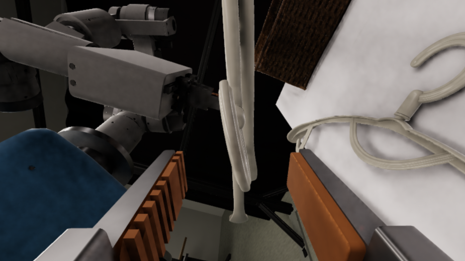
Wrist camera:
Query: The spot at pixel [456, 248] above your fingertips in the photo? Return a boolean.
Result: False
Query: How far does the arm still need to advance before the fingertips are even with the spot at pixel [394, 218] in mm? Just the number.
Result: 76
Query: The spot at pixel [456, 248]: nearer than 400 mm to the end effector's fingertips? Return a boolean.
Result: True
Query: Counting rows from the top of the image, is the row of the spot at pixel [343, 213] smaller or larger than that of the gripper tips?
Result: Larger
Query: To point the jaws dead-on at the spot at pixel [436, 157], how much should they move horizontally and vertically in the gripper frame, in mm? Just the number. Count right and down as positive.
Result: [155, 33]
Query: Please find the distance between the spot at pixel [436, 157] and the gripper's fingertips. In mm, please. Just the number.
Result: 174
